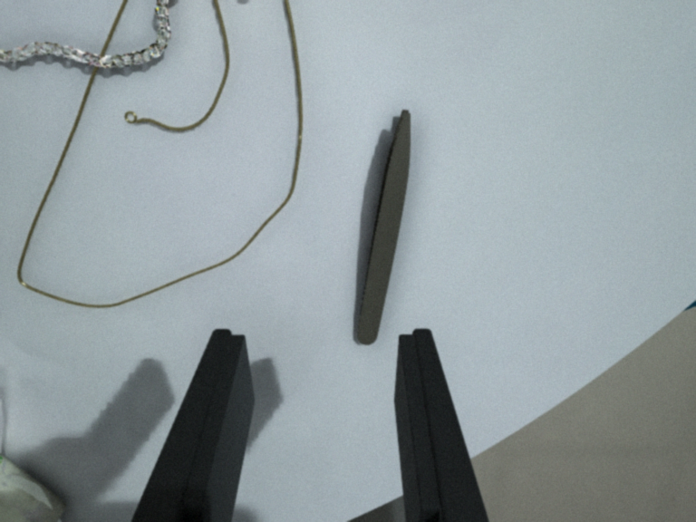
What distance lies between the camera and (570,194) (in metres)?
0.173

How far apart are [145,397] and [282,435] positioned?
0.191ft

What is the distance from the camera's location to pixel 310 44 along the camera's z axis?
156 mm

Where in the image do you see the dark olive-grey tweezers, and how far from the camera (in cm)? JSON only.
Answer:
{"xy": [372, 311], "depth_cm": 18.5}

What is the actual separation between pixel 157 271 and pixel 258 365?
53 mm

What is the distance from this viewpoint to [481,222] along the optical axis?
0.580 ft

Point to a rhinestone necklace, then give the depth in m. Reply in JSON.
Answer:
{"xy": [150, 53], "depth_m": 0.153}

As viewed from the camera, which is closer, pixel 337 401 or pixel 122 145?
pixel 122 145

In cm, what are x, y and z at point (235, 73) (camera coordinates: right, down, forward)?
(-3.6, -5.9, 15.9)

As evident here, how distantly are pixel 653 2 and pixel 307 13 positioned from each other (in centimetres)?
10.5

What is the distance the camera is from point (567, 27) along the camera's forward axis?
154 millimetres

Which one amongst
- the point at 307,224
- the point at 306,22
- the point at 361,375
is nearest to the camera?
the point at 306,22

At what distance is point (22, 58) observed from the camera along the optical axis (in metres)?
0.155

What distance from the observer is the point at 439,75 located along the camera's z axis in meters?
0.159

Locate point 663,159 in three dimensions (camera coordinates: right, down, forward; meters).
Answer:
(0.106, -0.034, 0.168)

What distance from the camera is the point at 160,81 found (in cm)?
16.0

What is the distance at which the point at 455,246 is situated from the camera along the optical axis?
0.591ft

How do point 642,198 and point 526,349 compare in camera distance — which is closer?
point 642,198

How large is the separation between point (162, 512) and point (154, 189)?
0.397 ft
